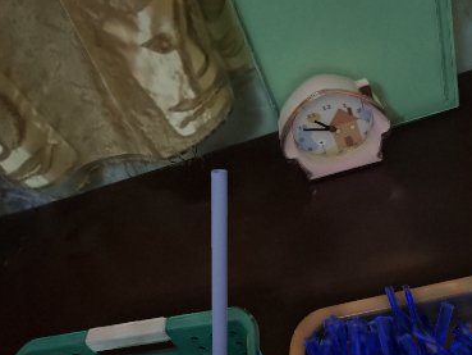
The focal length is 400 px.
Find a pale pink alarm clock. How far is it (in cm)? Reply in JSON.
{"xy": [321, 110], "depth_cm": 41.7}
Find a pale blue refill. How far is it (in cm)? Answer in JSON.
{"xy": [218, 351], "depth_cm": 8.6}
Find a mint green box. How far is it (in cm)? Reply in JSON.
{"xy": [363, 7], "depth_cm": 39.7}
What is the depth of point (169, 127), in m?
0.48
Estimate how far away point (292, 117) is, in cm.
41.8
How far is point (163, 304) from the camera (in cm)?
41.2
